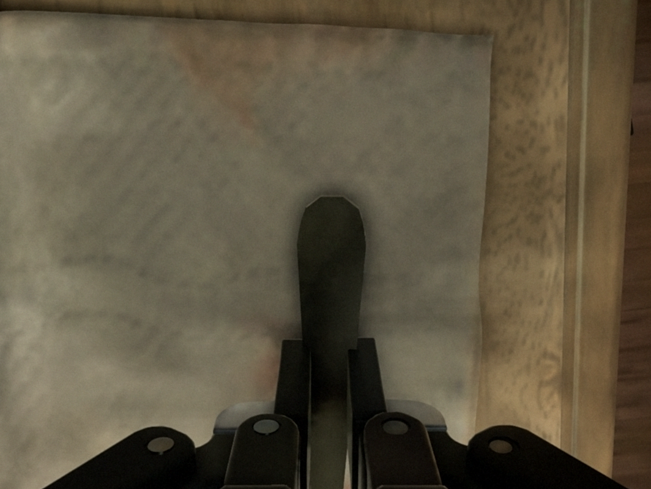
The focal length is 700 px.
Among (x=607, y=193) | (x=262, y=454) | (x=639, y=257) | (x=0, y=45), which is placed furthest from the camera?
(x=639, y=257)

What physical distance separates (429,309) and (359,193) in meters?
0.04

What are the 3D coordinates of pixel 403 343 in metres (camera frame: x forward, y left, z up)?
(0.192, -0.021, -0.027)

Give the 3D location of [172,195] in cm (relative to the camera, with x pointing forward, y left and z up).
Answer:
(17.6, 3.9, 1.2)

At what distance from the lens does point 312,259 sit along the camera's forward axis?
6.34 inches

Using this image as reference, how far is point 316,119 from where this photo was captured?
6.66 inches

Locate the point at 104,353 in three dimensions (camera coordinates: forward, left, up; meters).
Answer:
(0.192, 0.061, -0.030)

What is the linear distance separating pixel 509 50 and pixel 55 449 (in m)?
0.17

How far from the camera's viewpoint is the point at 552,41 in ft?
0.54

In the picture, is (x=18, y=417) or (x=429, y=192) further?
(x=18, y=417)

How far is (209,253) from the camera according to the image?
18.2 cm

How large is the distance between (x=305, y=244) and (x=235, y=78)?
43 mm

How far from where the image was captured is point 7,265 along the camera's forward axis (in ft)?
0.59

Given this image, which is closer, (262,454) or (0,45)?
(262,454)

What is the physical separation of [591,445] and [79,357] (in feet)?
0.49

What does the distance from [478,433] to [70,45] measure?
0.400 ft

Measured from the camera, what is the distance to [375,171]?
0.17 m

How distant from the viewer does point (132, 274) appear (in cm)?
18.4

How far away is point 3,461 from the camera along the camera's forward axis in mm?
205

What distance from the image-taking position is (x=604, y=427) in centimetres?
21.0

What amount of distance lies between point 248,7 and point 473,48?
5.3 cm

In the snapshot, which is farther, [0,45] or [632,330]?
[632,330]

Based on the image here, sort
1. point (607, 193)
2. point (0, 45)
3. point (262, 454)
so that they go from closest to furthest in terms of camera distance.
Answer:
point (262, 454), point (0, 45), point (607, 193)
